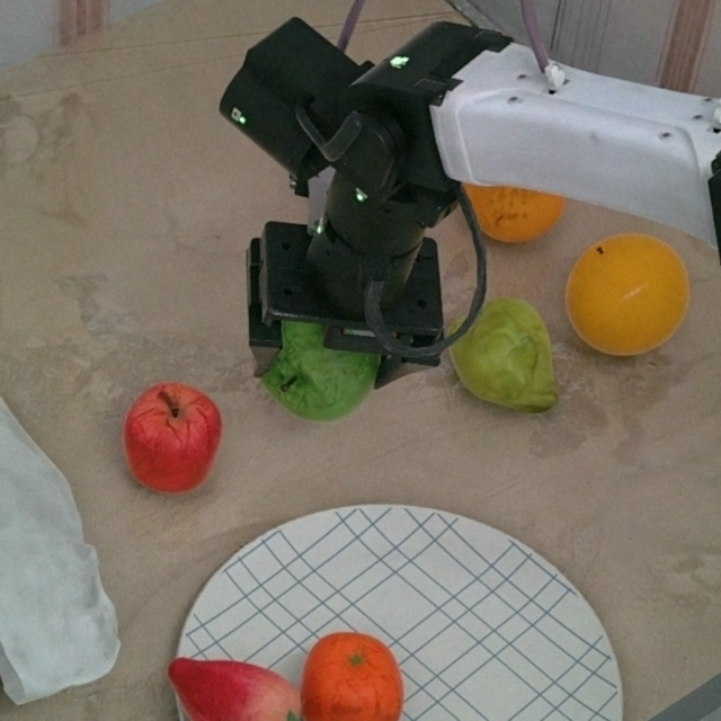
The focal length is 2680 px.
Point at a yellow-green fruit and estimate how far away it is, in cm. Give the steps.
Position in the image: (492, 366)
Edge pixels: (491, 300), (510, 407)
Size in pixels = √((510 - 491)² + (407 - 300)²) = 109 px
Physical size ≈ 6.7 cm
Distance from the camera = focal length × physical size / size in pixels = 2680 × 6.7 / 109 = 164.7 cm
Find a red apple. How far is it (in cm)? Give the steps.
Position in the image: (181, 447)
Edge pixels: (153, 490), (188, 385)
Size in pixels = √((188 - 153)² + (490 - 385)²) = 111 px
Physical size ≈ 6.5 cm
Distance from the camera = focal length × physical size / size in pixels = 2680 × 6.5 / 111 = 156.9 cm
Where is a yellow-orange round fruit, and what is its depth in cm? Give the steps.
Position in the image: (644, 291)
Edge pixels: (565, 294), (689, 294)
Size in pixels = 689 - 565 = 124 px
Physical size ≈ 7.7 cm
Distance from the camera = focal length × physical size / size in pixels = 2680 × 7.7 / 124 = 166.4 cm
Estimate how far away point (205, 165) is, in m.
1.789
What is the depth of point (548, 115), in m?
1.295
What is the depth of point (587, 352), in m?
1.710
